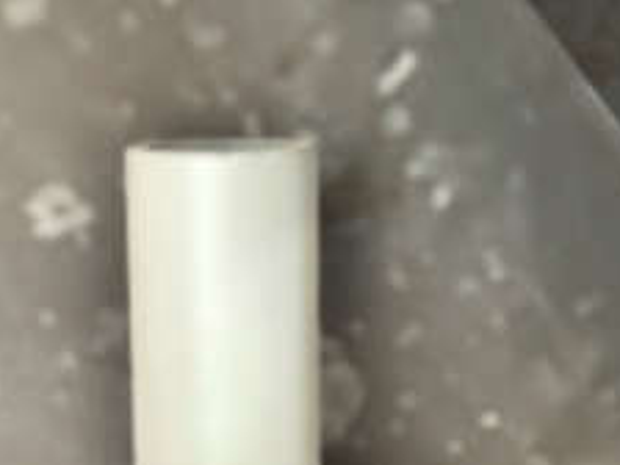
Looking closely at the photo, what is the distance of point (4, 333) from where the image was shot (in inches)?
6.48

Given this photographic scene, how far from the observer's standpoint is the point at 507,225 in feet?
0.580

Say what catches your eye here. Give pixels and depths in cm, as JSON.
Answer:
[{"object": "long pale tube", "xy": [217, 463], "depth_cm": 15.0}]

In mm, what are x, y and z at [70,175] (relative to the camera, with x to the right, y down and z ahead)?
(-29, -7, 164)

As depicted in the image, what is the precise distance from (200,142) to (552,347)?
55 mm

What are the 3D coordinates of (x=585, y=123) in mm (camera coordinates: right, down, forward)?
(35, -14, 177)

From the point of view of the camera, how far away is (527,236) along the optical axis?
7.00 inches

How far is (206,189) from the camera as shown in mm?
145

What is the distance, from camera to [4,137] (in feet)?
0.529

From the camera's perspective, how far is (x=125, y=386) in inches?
6.65

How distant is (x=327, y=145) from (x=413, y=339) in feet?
0.092

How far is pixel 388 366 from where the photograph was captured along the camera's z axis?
17.6 centimetres

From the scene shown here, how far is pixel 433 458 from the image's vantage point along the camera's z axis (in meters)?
0.179
